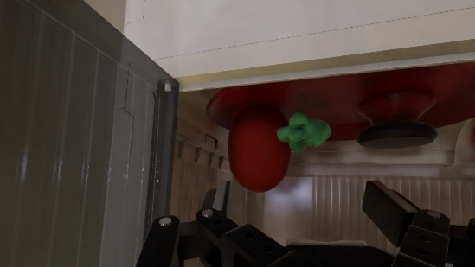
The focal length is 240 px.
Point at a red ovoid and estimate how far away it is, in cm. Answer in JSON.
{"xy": [252, 143], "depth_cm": 25.0}
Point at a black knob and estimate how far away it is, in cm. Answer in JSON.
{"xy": [402, 122], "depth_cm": 21.9}
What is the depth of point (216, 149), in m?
0.320
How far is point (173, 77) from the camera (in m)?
0.147
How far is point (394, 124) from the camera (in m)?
0.219
